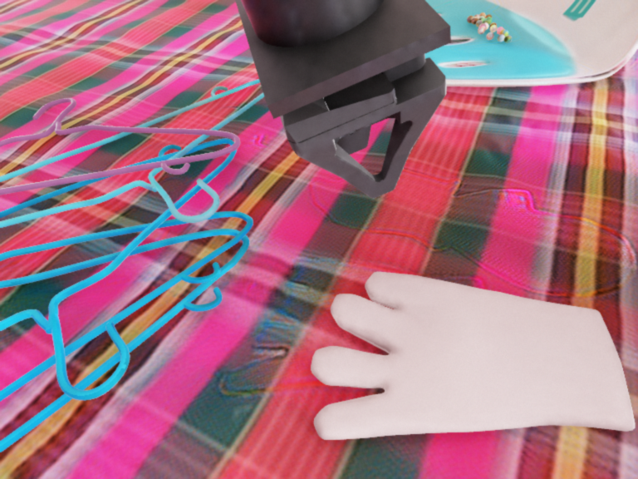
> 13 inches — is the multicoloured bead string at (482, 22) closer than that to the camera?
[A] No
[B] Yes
A
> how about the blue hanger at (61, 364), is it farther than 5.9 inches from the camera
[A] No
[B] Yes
B
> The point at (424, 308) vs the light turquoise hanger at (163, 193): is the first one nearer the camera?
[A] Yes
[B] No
A
